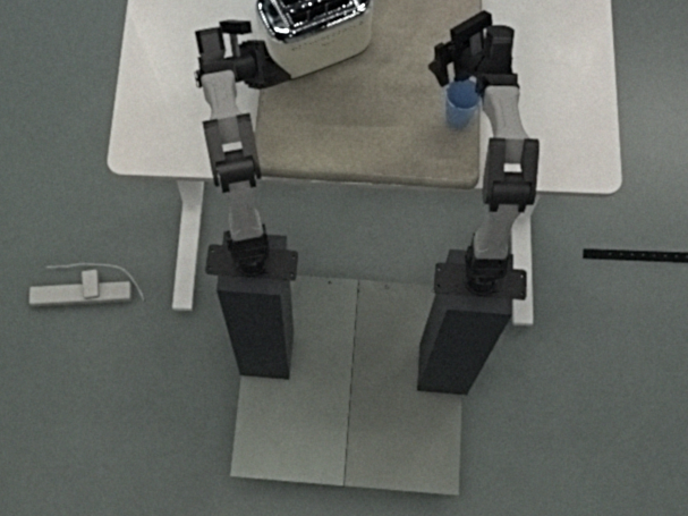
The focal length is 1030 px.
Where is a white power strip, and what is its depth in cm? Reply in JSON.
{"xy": [56, 294], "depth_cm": 305.1}
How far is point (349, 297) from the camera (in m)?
3.00
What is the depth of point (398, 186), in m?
2.38
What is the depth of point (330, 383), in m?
2.91
